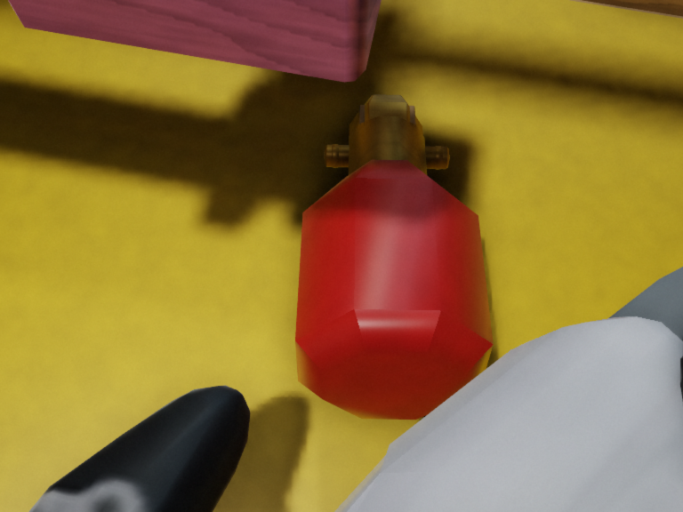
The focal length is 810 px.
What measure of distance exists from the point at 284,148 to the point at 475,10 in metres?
0.050

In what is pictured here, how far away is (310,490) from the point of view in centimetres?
13.2

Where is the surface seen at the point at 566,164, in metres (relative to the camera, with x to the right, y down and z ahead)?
(0.043, -0.017, 0.154)

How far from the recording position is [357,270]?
0.112m

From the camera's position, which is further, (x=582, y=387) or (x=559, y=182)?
(x=559, y=182)

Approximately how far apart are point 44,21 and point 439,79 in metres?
0.106

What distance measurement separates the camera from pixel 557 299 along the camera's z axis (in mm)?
144

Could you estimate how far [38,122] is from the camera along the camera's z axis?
157mm

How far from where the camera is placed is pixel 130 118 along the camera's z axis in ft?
0.516

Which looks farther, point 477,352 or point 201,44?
point 477,352

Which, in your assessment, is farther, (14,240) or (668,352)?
(14,240)

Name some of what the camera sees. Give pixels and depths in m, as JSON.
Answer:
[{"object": "bulb", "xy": [390, 300], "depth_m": 0.109}]

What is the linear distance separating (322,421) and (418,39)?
7.9 centimetres

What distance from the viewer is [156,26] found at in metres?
0.063

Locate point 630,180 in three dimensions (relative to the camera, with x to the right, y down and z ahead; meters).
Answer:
(0.054, -0.014, 0.153)

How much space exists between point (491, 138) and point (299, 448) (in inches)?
2.70

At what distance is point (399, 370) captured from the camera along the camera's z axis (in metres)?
0.113

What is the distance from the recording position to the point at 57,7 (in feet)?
0.208
